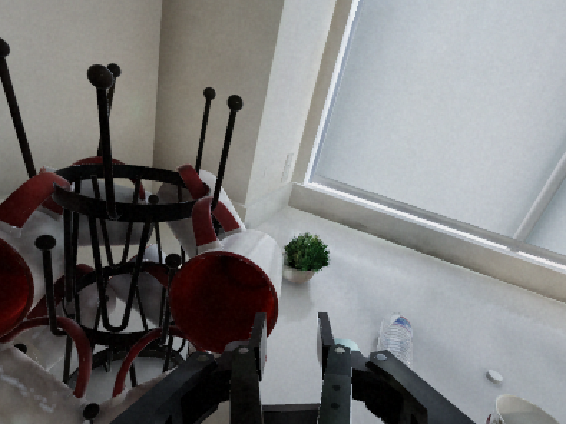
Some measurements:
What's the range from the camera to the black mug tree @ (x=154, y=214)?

23.5 cm

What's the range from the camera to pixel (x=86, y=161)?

31.2 cm

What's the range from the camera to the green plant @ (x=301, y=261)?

71.5 cm

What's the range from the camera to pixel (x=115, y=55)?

75.8 cm

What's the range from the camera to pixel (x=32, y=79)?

61.3 cm

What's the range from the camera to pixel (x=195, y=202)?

26.2 cm

